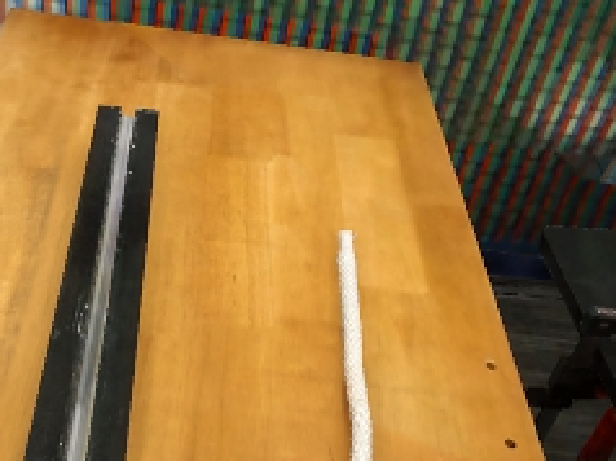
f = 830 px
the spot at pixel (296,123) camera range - 103.4 centimetres.
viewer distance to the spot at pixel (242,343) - 74.6 centimetres.
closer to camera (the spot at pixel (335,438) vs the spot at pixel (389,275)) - The spot at pixel (335,438).
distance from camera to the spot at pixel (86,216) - 74.0 centimetres.
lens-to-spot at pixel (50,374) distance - 60.7 centimetres.
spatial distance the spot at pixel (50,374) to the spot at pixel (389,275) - 37.0 centimetres.
